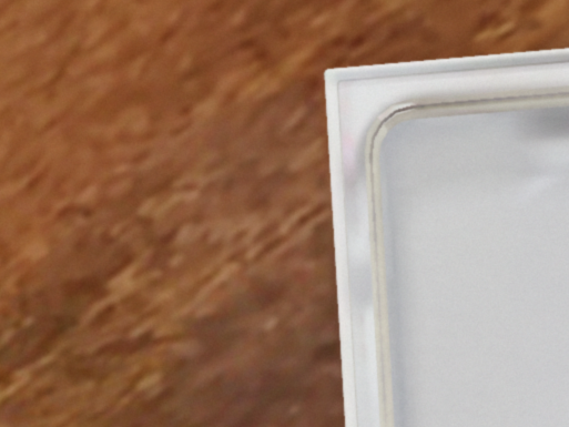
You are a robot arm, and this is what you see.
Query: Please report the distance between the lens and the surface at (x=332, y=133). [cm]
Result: Approx. 16.9cm.
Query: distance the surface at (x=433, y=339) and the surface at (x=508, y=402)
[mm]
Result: Approx. 18mm.
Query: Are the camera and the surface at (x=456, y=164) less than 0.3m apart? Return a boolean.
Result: True
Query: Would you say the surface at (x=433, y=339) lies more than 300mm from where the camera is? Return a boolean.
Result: False
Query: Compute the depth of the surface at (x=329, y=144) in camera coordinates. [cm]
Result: Approx. 16.9cm.
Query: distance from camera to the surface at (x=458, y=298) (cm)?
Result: Approx. 20.9cm.
